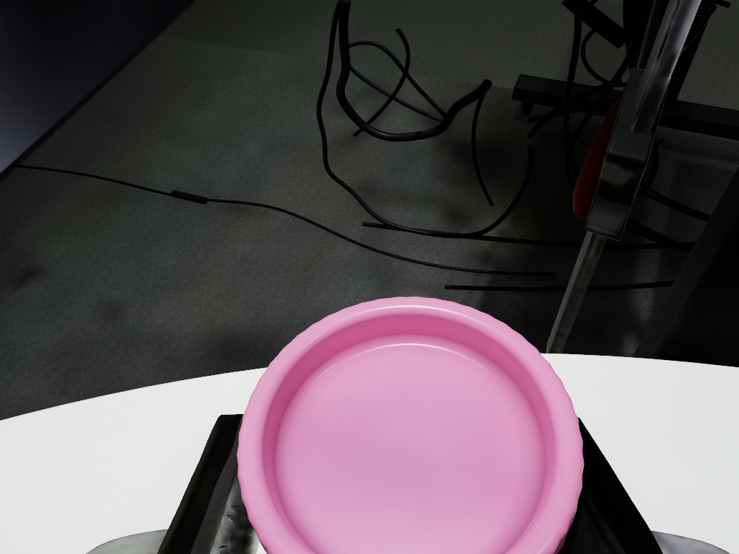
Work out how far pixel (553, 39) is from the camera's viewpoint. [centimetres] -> Roughly 168.4 centimetres.
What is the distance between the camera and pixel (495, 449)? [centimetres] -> I'd say 8.9 centimetres.
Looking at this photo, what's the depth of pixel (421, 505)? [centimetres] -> Looks like 8.4 centimetres.
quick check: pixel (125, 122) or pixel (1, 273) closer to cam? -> Closer: pixel (1, 273)
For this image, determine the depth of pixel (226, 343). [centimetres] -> I'd estimate 105.9 centimetres.
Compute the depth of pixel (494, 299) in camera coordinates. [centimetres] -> Somewhere near 109.8 centimetres.
